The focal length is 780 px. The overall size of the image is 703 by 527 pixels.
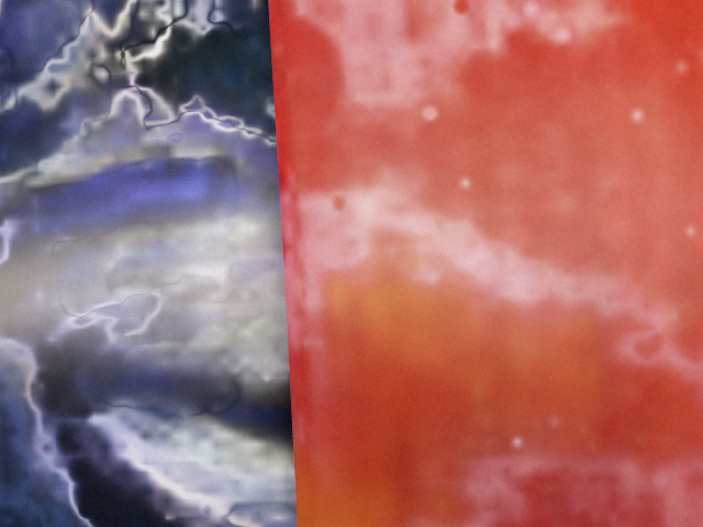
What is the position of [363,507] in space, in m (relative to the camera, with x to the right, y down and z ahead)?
(0.002, 0.043, 0.137)

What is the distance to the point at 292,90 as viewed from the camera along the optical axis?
0.135 metres

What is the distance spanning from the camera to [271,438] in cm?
14.8

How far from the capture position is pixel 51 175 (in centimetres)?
14.7

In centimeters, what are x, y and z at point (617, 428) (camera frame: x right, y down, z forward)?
(4.6, 2.9, 13.6)

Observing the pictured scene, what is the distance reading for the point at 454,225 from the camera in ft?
0.444

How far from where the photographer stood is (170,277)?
147 millimetres

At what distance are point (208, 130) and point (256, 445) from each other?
60mm

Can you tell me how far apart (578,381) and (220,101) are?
0.270 feet

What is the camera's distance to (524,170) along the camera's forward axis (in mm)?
135

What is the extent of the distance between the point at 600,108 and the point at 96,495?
4.59 inches

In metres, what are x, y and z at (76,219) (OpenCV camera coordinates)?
(-0.052, -0.008, 0.147)

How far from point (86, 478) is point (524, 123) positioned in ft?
0.342

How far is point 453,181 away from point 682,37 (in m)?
0.046

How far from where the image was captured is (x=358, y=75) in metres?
0.134

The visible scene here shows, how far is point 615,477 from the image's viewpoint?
0.137 meters

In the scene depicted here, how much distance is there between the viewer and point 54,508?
0.488 feet
